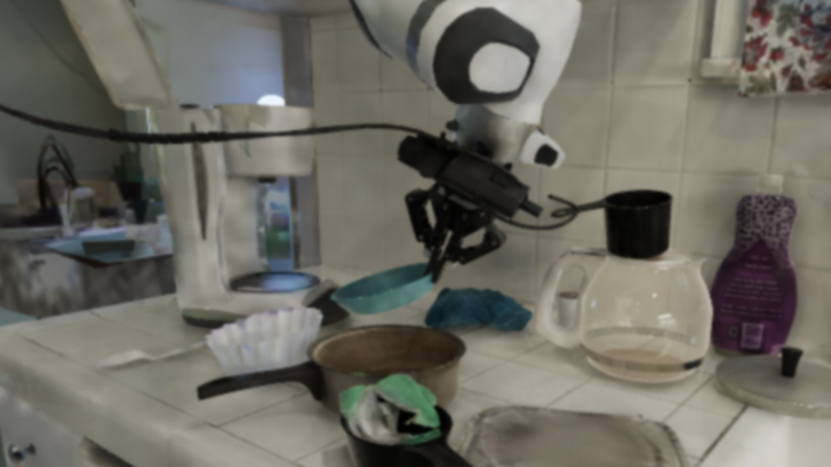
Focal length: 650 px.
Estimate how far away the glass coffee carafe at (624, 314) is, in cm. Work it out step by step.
Real span ≈ 20.6 cm
Edge pixels: (534, 313), (711, 316)
Span in the image = √((711 − 534)² + (316 − 313)²) = 177 px
Depth = focal length × real span / span in the image = 650 × 20.6 / 177 = 75.6 cm
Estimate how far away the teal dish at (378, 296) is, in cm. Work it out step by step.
Real span ≈ 11.6 cm
Edge pixels: (341, 306), (431, 276)
Span in the image = √((431 − 341)² + (306 − 276)²) = 95 px
Depth = focal length × real span / span in the image = 650 × 11.6 / 95 = 79.4 cm
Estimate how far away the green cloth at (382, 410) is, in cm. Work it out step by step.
Real span ≈ 8.0 cm
Edge pixels: (339, 413), (434, 407)
Span in the image = √((434 − 339)² + (413 − 407)²) = 95 px
Depth = focal length × real span / span in the image = 650 × 8.0 / 95 = 54.7 cm
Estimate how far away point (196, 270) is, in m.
0.91
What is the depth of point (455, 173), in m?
0.64
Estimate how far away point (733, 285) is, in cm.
82.0
